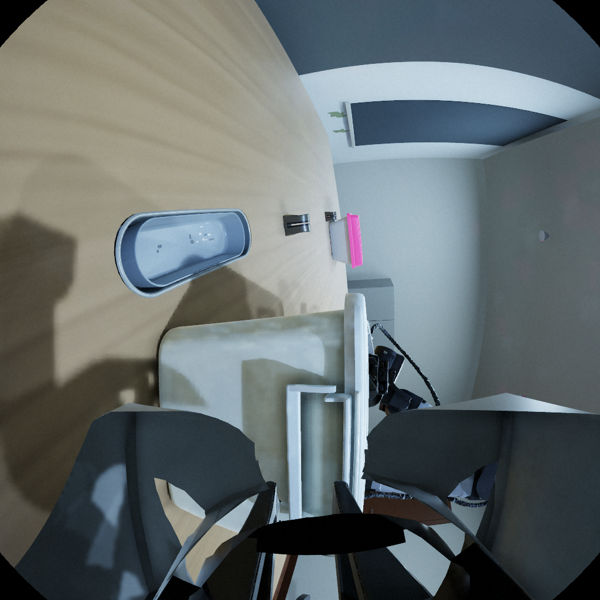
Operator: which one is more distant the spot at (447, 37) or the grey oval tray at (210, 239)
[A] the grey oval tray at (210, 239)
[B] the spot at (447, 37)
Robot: [B] the spot at (447, 37)
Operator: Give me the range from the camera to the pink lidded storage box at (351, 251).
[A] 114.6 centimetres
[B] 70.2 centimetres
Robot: [A] 114.6 centimetres
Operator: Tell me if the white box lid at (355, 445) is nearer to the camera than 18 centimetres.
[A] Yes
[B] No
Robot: [A] Yes
